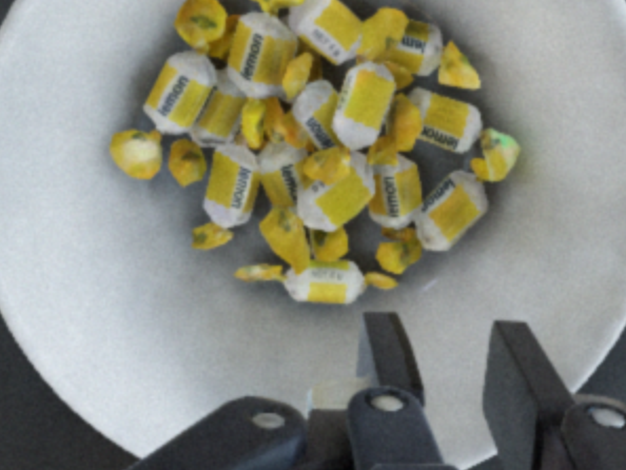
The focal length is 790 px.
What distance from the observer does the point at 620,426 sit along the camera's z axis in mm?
118

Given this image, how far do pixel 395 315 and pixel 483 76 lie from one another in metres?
0.107

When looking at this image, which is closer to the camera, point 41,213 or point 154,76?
point 41,213

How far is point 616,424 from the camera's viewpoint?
11.9 cm

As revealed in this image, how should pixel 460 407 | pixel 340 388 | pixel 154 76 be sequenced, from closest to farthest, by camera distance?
1. pixel 340 388
2. pixel 460 407
3. pixel 154 76

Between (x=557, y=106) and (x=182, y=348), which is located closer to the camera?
(x=557, y=106)

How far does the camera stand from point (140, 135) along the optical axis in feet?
0.752

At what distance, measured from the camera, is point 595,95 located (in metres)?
0.194

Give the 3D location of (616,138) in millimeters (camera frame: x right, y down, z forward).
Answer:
(74, -24, 192)

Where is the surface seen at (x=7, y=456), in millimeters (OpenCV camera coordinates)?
(-112, 81, 290)

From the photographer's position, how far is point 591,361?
19.5cm

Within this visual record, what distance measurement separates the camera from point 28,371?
280 millimetres

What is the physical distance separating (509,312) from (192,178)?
10.0cm

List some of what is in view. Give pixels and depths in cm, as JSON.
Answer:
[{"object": "sweet", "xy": [376, 81], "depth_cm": 22.2}]

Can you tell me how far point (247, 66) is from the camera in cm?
22.1

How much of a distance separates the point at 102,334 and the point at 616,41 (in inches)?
5.82

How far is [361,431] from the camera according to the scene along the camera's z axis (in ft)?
0.365

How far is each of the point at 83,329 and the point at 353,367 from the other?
0.082 metres
